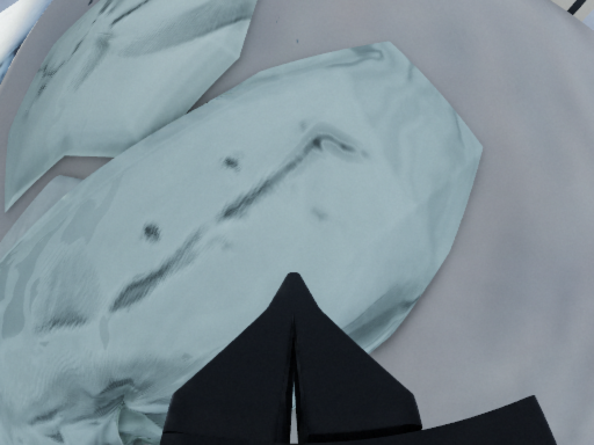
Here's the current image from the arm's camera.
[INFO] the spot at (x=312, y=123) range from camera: 25.2 cm
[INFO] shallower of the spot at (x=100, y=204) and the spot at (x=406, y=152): The spot at (x=100, y=204)
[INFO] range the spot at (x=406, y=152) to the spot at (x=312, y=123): 9.5 cm
